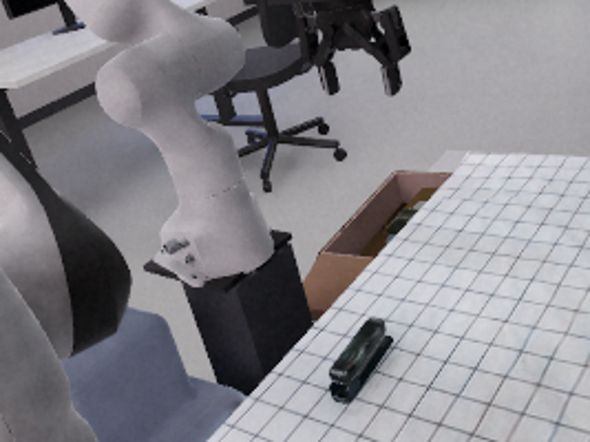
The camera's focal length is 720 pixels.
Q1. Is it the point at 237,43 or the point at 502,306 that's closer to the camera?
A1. point at 502,306

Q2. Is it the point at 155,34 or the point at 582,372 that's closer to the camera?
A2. point at 582,372

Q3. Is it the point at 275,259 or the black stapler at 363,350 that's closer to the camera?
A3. black stapler at 363,350

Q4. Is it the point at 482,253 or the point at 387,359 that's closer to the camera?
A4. point at 387,359

